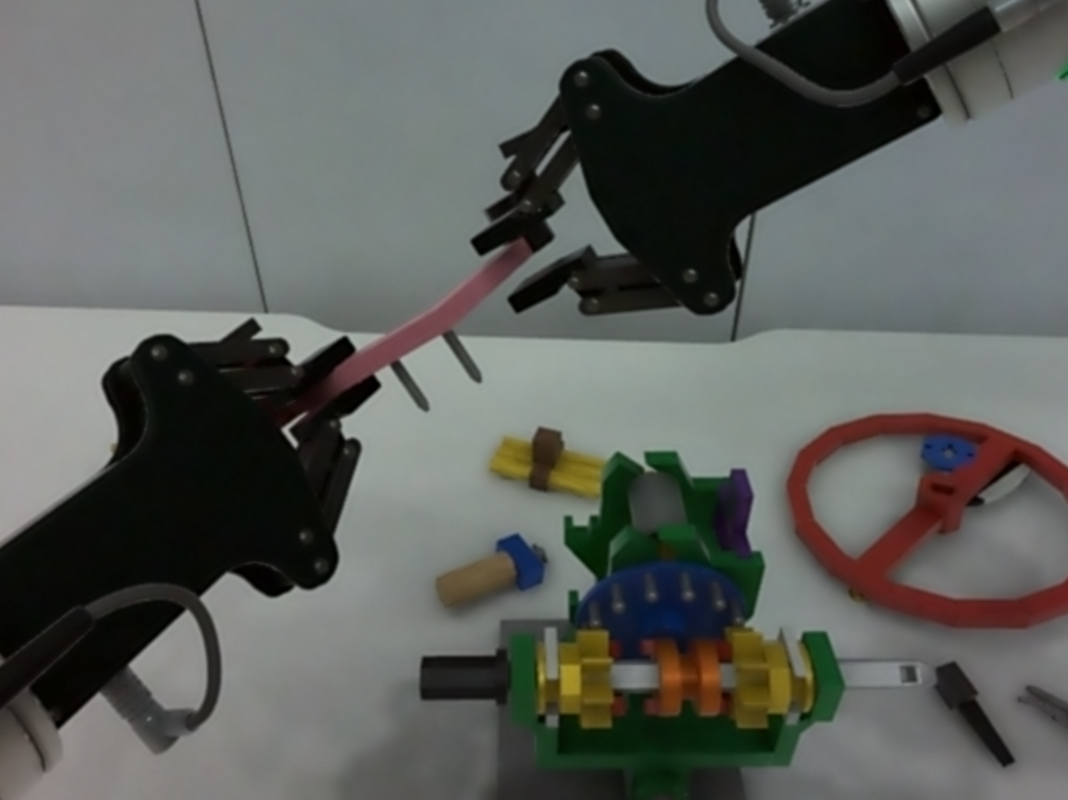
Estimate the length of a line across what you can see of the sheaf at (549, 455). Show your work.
Physical size ~ 4.0 cm
Opposite edges: (541, 490), (556, 430)
Apparent size = sqrt((556 - 541)**2 + (490 - 430)**2) = 62 px
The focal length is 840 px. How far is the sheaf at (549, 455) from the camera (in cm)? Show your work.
Distance from the camera = focal length * physical size / apparent size = 840 * 4.0 / 62 = 54.2 cm
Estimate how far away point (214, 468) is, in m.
0.243
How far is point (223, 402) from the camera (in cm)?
25.2
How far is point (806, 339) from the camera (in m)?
0.679
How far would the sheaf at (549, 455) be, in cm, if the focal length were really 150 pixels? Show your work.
Distance from the camera = focal length * physical size / apparent size = 150 * 4.0 / 62 = 9.7 cm
